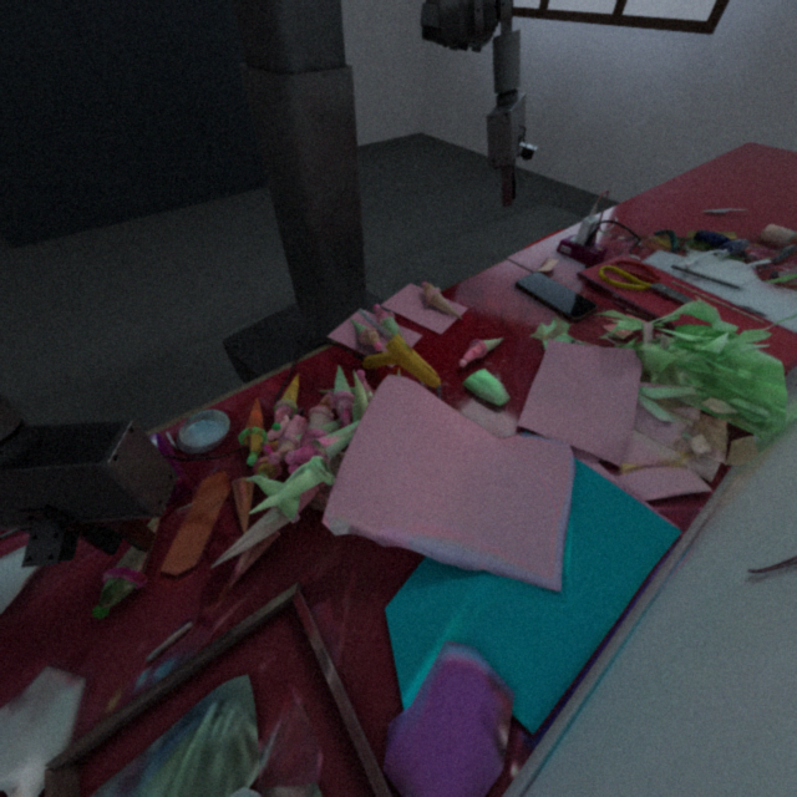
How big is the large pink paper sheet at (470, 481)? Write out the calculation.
Real span ≈ 29.1 cm
Opposite edges: (346, 449), (570, 508)
Span in the image = √((570 - 346)² + (508 - 449)²) = 232 px
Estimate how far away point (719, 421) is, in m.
0.507
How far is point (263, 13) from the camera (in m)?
0.526
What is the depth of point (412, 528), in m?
0.380
